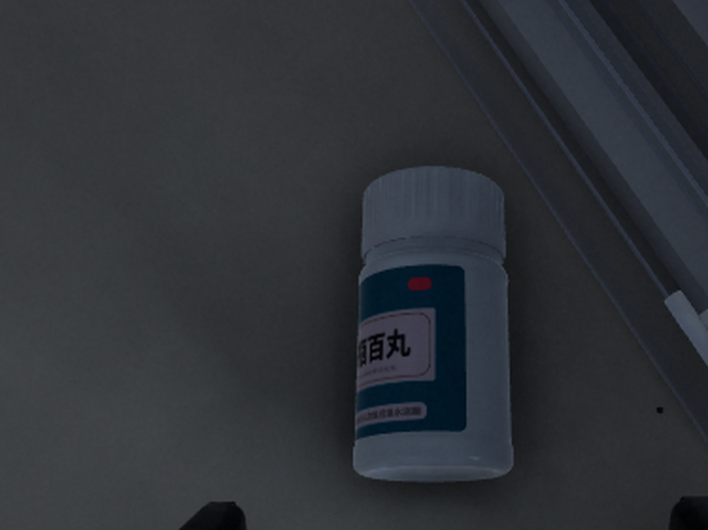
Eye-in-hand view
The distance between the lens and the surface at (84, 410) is 0.230 m.
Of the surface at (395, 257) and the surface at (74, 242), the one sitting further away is the surface at (74, 242).
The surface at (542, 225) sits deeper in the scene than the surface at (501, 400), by 0.046 m.
